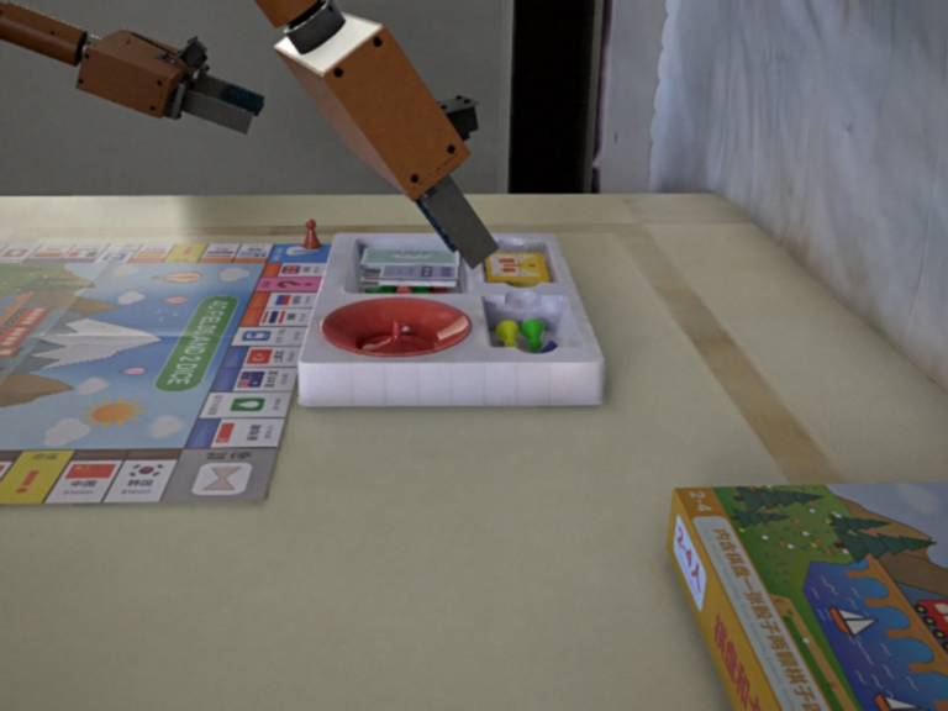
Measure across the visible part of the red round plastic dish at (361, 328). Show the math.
Physical size ≈ 10.1 cm
Opposite edges: (320, 327), (471, 327)
Size in the image = 471 - 320 = 151 px
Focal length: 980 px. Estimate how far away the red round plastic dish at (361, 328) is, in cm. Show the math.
Depth = focal length * physical size / size in the image = 980 * 10.1 / 151 = 65.5 cm
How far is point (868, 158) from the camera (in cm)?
76.3
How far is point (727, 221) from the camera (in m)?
1.009
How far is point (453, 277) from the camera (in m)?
0.765
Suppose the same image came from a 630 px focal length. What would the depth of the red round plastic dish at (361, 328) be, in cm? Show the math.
Depth = focal length * physical size / size in the image = 630 * 10.1 / 151 = 42.1 cm
